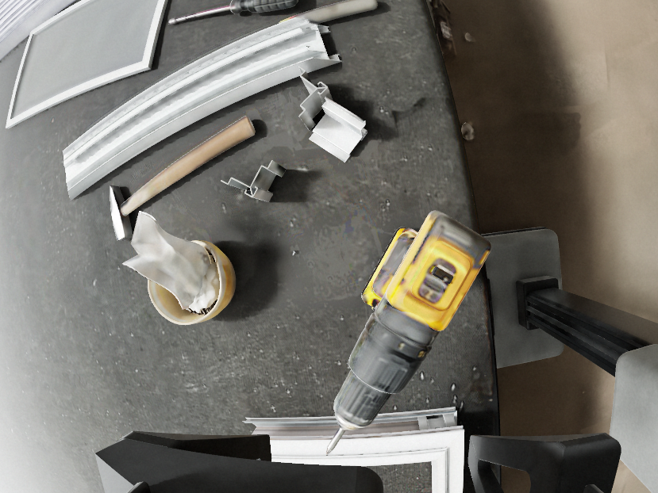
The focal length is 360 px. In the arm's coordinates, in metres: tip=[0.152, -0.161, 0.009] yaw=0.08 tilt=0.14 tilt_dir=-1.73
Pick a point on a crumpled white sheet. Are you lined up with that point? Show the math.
Crumpled white sheet: at (179, 264)
Going straight down, the gripper lands at: (375, 372)
Offset right in the image ≈ -0.219 m
Offset up in the image ≈ 0.068 m
Image right, in the arm's axes = (cos(yaw), sin(yaw)) = (cos(0.08), sin(0.08)) = (0.997, 0.080)
Image up, in the arm's axes = (-sin(yaw), cos(yaw)) = (-0.080, 0.997)
Move = offset right × image right + offset up × image up = -0.219 × (0.997, 0.080) + 0.068 × (-0.080, 0.997) = (-0.224, 0.050) m
Goal = tip + move = (0.152, -0.161) + (-0.224, 0.050) = (-0.072, -0.111) m
Length of the move = √((-0.224)² + 0.050²) = 0.230 m
Lined up (within 0.02 m)? 0.230 ≥ 0.02, so no
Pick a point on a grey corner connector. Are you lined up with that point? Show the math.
Grey corner connector: at (260, 193)
Going straight down, the gripper lands at: (375, 372)
Offset right in the image ≈ -0.140 m
Offset up in the image ≈ 0.146 m
Image right, in the arm's axes = (cos(yaw), sin(yaw)) = (cos(0.08), sin(0.08)) = (0.997, 0.080)
Image up, in the arm's axes = (-sin(yaw), cos(yaw)) = (-0.080, 0.997)
Move = offset right × image right + offset up × image up = -0.140 × (0.997, 0.080) + 0.146 × (-0.080, 0.997) = (-0.151, 0.134) m
Goal = tip + move = (0.152, -0.161) + (-0.151, 0.134) = (0.001, -0.027) m
Length of the move = √((-0.151)² + 0.134²) = 0.202 m
Lined up (within 0.02 m)? 0.202 ≥ 0.02, so no
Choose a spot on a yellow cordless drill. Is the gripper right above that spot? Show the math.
Yellow cordless drill: at (441, 252)
Going straight down, the gripper lands at: (375, 372)
Offset right in the image ≈ 0.043 m
Offset up in the image ≈ 0.083 m
Image right, in the arm's axes = (cos(yaw), sin(yaw)) = (cos(0.08), sin(0.08)) = (0.997, 0.080)
Image up, in the arm's axes = (-sin(yaw), cos(yaw)) = (-0.080, 0.997)
Move = offset right × image right + offset up × image up = 0.043 × (0.997, 0.080) + 0.083 × (-0.080, 0.997) = (0.036, 0.086) m
Goal = tip + move = (0.152, -0.161) + (0.036, 0.086) = (0.188, -0.075) m
Length of the move = √(0.036² + 0.086²) = 0.093 m
Lined up (within 0.02 m)? 0.093 ≥ 0.02, so no
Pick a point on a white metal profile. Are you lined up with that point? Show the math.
White metal profile: at (335, 128)
Going straight down, the gripper lands at: (375, 372)
Offset right in the image ≈ -0.056 m
Offset up in the image ≈ 0.231 m
Image right, in the arm's axes = (cos(yaw), sin(yaw)) = (cos(0.08), sin(0.08)) = (0.997, 0.080)
Image up, in the arm's axes = (-sin(yaw), cos(yaw)) = (-0.080, 0.997)
Move = offset right × image right + offset up × image up = -0.056 × (0.997, 0.080) + 0.231 × (-0.080, 0.997) = (-0.074, 0.226) m
Goal = tip + move = (0.152, -0.161) + (-0.074, 0.226) = (0.078, 0.065) m
Length of the move = √((-0.074)² + 0.226²) = 0.238 m
Lined up (within 0.02 m)? 0.238 ≥ 0.02, so no
